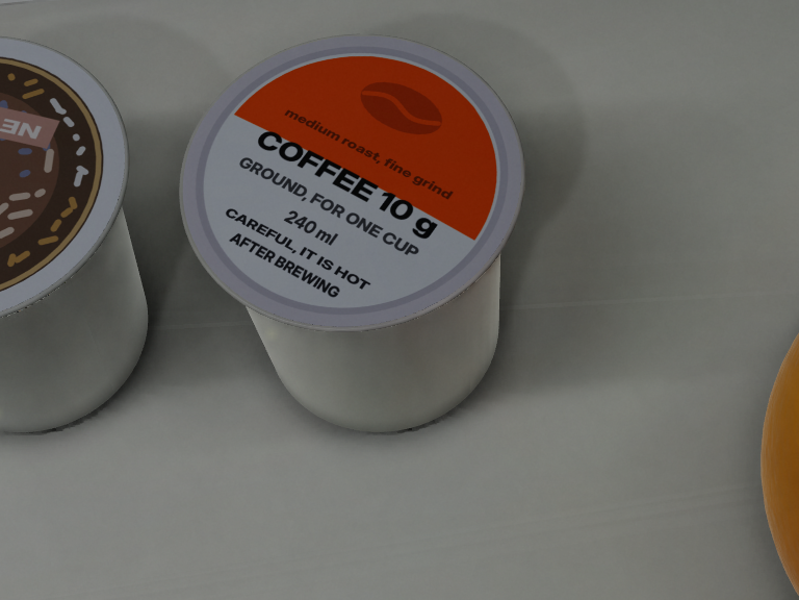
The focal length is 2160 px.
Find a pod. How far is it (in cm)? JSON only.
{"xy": [316, 154], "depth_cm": 30.6}
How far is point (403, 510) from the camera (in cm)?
33.1
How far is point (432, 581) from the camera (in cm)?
32.5
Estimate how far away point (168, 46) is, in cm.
37.7
